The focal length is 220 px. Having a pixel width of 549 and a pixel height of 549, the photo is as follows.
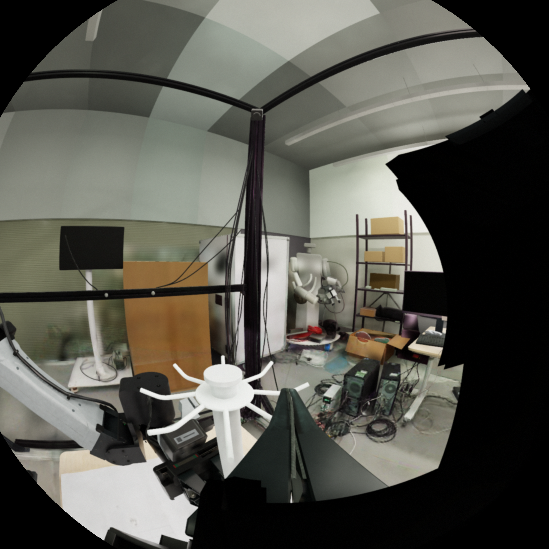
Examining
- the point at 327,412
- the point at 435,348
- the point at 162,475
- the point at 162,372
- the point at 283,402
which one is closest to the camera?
the point at 283,402

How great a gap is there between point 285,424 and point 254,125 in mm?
1662

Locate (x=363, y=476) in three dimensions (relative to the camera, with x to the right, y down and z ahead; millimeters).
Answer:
(22, 50, 34)

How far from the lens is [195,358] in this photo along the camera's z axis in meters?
1.736

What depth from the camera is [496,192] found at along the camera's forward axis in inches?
0.51

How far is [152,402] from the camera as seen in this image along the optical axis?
0.205 m

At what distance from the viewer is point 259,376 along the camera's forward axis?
15.8 cm

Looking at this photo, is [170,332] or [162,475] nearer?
[162,475]

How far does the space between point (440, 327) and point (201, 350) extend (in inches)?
77.13

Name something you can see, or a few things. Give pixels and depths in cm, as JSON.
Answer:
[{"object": "white hook stand", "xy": [223, 388], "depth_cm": 11.7}]

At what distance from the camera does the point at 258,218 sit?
4.369 ft

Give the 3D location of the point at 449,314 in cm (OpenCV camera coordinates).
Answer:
(1.3, 0.3, 1.2)

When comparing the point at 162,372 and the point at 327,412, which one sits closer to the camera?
the point at 327,412

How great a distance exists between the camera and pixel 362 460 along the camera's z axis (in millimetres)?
886

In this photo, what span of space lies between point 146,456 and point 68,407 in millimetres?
409

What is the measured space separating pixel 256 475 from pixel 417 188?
6.4 cm

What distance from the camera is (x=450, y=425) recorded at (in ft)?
3.129

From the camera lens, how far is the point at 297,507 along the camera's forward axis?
10mm
